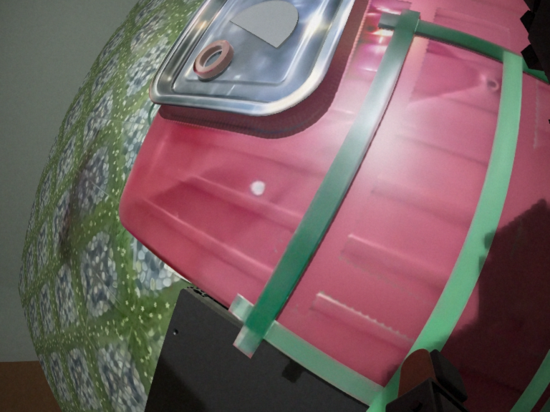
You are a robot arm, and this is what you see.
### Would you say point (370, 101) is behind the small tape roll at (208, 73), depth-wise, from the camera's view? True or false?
false

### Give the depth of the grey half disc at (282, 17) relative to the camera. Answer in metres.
0.206 m

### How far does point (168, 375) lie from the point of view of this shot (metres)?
0.280 m

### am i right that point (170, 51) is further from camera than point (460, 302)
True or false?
true

